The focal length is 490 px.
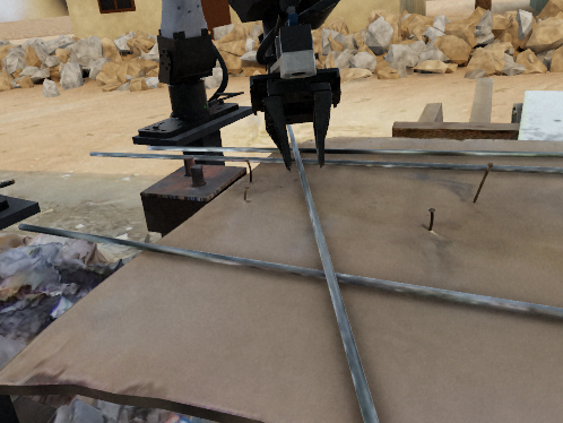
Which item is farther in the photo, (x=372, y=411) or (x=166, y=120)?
(x=166, y=120)

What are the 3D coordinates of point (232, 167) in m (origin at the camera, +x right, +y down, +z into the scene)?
(-0.062, -0.055, 0.620)

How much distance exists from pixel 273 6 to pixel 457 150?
0.283 meters

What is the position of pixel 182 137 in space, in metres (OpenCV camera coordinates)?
(-0.155, -0.116, 0.769)

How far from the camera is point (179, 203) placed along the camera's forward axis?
55.6 centimetres

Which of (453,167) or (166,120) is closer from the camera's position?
(453,167)

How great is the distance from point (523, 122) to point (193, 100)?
51.6 cm

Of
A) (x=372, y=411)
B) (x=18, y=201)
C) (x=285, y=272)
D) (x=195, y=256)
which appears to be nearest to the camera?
(x=372, y=411)

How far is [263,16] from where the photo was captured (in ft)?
1.918

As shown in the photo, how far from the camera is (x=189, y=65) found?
774mm

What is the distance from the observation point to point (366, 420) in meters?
0.247

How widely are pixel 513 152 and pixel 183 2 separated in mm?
515

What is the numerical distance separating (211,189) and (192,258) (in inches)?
5.76

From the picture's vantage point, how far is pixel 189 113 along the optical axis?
82.4cm

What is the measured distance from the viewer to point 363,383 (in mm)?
267

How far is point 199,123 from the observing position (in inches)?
32.47

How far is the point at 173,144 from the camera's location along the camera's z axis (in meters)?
0.759

